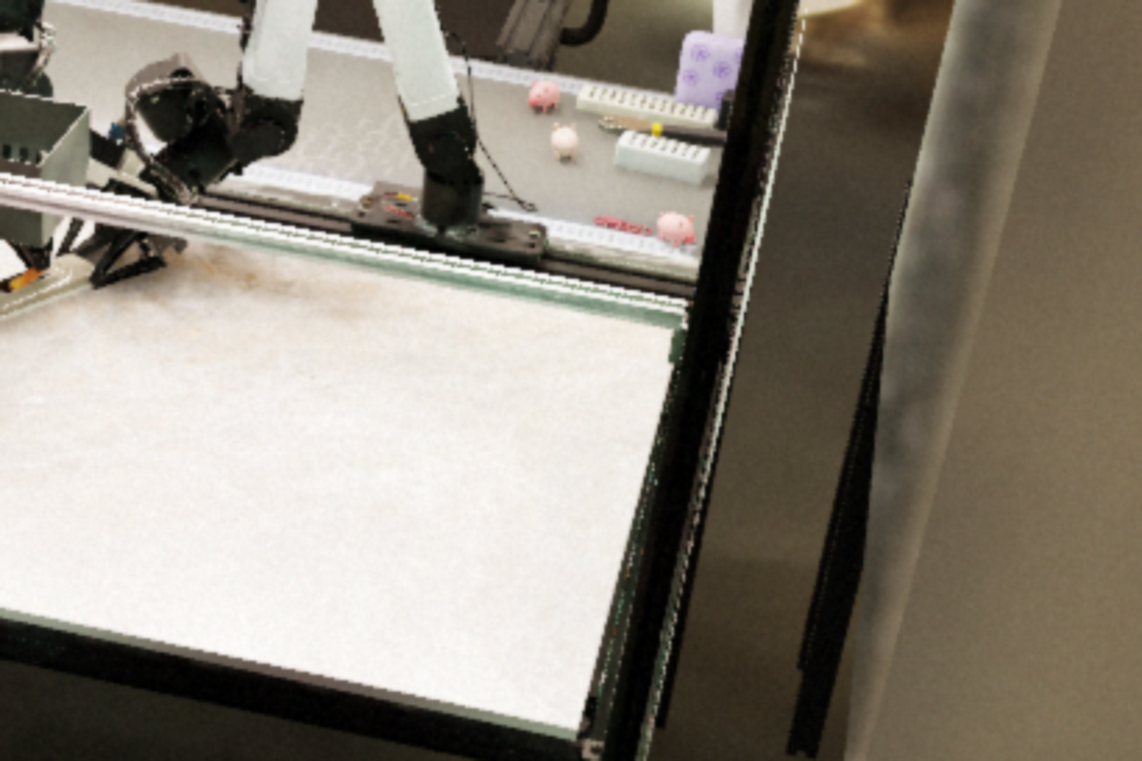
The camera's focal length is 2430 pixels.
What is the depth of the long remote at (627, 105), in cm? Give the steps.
Actual span ≈ 16.0 cm
Endpoints: (579, 97), (715, 120)
Span in pixels = √((715 − 579)² + (120 − 97)²) = 138 px
Depth = focal length × actual span ÷ span in pixels = 2430 × 16.0 ÷ 138 = 281.7 cm
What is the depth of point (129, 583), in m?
1.98
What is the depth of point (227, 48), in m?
2.88
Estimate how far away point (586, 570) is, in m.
2.06
